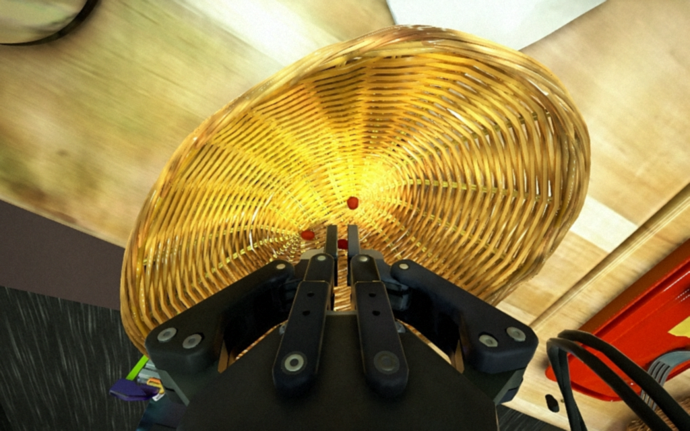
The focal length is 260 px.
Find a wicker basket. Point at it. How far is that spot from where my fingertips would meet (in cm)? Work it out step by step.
Where the fingertips would meet: at (343, 238), depth ~ 17.0 cm
Wicker basket: at (348, 85), depth ~ 11.5 cm
Ahead = object depth - fingertip depth = 11.5 - 17.0 = -5.5 cm
Right of the fingertips ~ 0.3 cm
Down from the fingertips ~ -7.3 cm
Distance = sqrt(ahead**2 + right**2 + down**2) = sqrt((-5.5)**2 + 0.3**2 + (-7.3)**2) = 9.1 cm
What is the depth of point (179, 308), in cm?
16.2
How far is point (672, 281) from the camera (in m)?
0.20
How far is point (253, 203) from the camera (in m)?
0.18
